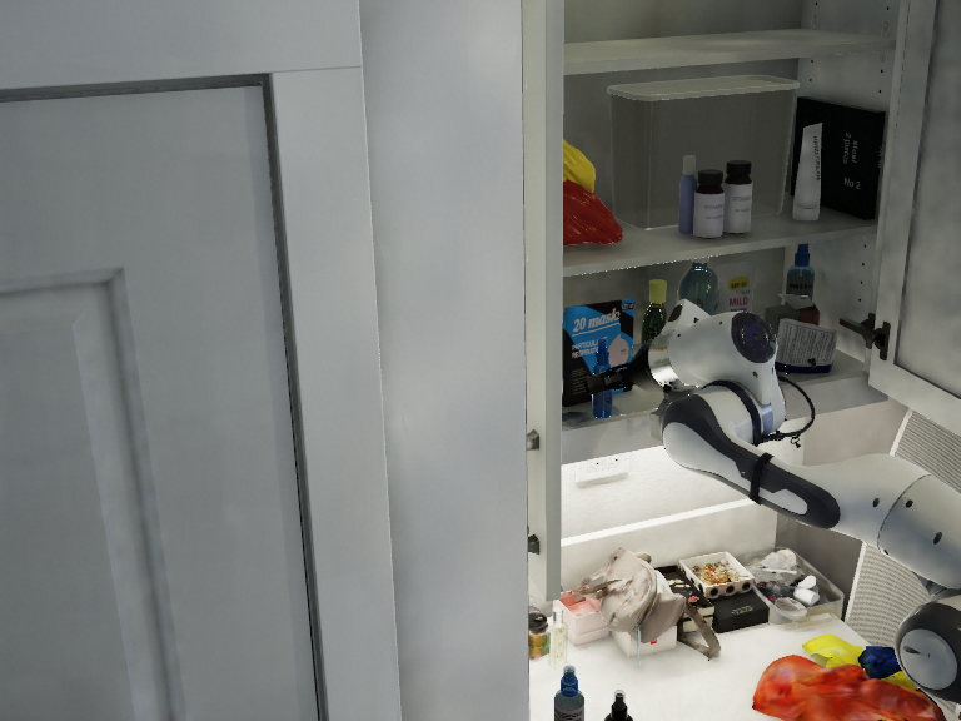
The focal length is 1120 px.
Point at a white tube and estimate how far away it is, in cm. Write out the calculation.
Location: (805, 205)
Endpoints: (805, 221), (813, 125)
Span in pixels = sqrt((813 - 805)**2 + (221 - 125)**2) = 96 px
Real span ~ 15.6 cm
Distance = focal length * real span / span in pixels = 1120 * 15.6 / 96 = 182.0 cm
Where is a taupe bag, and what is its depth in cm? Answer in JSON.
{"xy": [625, 592], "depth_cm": 201.1}
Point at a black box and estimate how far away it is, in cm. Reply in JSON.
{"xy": [728, 612], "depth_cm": 212.1}
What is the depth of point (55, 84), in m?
0.90
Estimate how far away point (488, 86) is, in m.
1.04
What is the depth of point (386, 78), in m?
1.00
